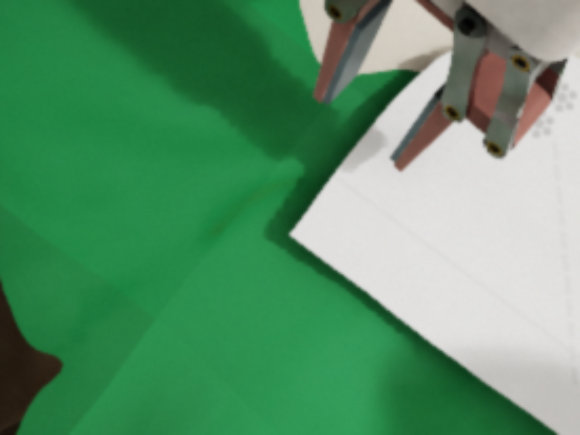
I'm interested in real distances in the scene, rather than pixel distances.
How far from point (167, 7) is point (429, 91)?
0.13 meters

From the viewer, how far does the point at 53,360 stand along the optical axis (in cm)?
87.8

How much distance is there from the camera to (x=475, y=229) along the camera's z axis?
38.4cm

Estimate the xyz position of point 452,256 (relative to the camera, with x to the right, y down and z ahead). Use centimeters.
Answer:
(7.1, 1.7, 38.5)

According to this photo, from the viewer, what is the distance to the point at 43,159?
1.370 feet

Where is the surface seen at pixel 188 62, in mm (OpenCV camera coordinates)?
(-47, -73, 423)

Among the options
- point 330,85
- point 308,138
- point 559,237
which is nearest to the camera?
point 330,85

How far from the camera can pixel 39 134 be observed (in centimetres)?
41.7

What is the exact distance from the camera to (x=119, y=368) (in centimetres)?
43.7

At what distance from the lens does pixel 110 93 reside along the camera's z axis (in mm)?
422

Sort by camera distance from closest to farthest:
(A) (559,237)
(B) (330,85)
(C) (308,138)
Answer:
(B) (330,85), (A) (559,237), (C) (308,138)

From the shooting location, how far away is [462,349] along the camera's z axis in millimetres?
383

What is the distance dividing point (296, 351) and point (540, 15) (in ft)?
0.73

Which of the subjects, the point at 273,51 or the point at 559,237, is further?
the point at 273,51

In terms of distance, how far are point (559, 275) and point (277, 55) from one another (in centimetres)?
16.5

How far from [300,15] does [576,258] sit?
0.17 m

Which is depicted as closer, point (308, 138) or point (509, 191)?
point (509, 191)

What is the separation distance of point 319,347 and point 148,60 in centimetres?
15.7

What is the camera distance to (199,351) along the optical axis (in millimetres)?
420

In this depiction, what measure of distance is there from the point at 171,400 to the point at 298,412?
0.07 m

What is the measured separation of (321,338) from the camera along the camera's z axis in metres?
0.41

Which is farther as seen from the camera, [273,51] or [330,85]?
[273,51]

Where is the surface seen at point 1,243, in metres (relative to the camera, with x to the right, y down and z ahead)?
(-0.132, 0.012, 0.411)
